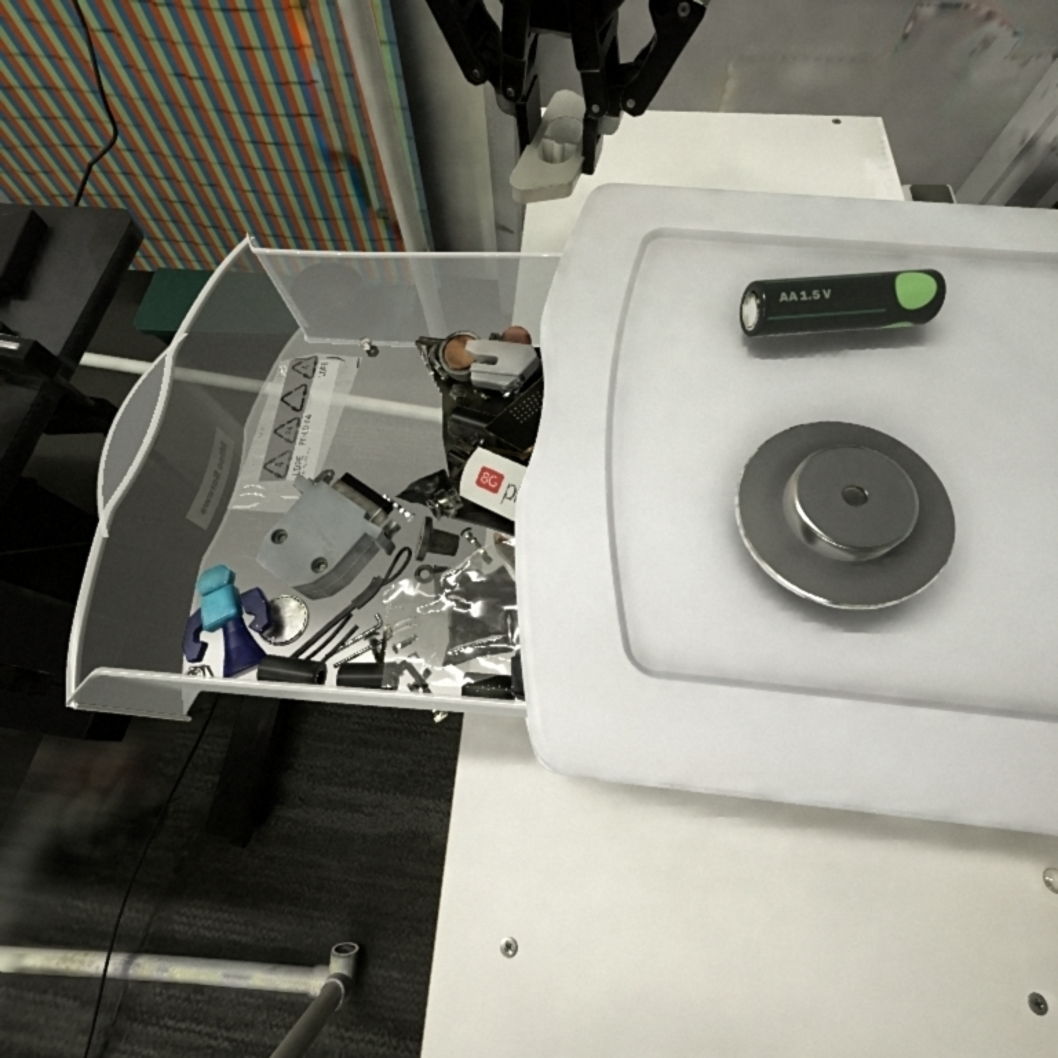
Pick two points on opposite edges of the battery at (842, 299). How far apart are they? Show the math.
Actual span ≈ 1.4 cm
Opposite edges: (841, 274), (844, 330)
Apparent span = √((844 - 841)² + (330 - 274)²) = 56 px
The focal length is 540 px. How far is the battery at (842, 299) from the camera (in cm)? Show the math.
Depth = focal length · actual span / apparent span = 540 · 1.4 / 56 = 13.5 cm
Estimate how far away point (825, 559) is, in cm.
11.3
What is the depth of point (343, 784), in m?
0.99
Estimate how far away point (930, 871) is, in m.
0.25
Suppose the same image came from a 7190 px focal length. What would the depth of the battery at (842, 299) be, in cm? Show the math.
Depth = focal length · actual span / apparent span = 7190 · 1.4 / 56 = 179.8 cm
